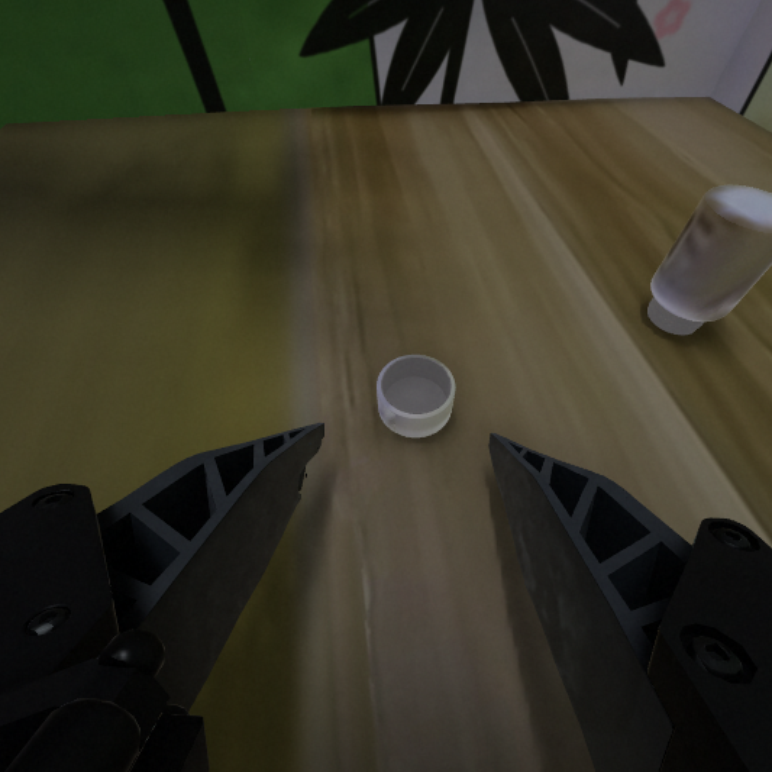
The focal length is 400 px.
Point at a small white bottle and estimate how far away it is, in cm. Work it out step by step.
Position in the image: (727, 251)
Endpoints: (683, 228), (750, 288)
Apparent span = √((750 − 683)² + (288 − 228)²) = 90 px
True span ≈ 3.3 cm
Depth = focal length × true span ÷ apparent span = 400 × 3.3 ÷ 90 = 14.7 cm
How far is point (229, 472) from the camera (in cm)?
8.6
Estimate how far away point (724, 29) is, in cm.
34.1
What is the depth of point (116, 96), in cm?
29.3
